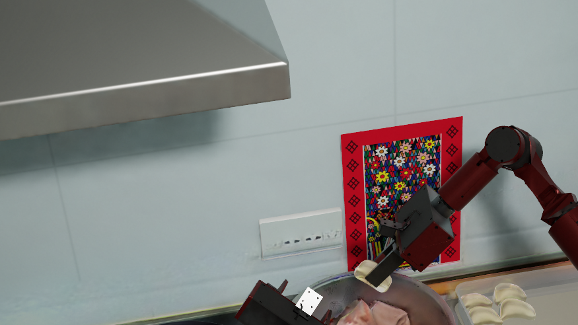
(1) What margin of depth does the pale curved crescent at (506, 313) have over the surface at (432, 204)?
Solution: 0.30m
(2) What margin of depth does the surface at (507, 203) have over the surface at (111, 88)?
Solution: 0.80m
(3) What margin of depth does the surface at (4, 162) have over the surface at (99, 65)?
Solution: 0.54m
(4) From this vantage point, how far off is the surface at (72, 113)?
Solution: 1.24m
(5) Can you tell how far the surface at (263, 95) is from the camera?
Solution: 1.27m
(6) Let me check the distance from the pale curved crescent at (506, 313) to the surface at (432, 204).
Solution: 0.41m
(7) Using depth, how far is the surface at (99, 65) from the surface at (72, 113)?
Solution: 0.07m
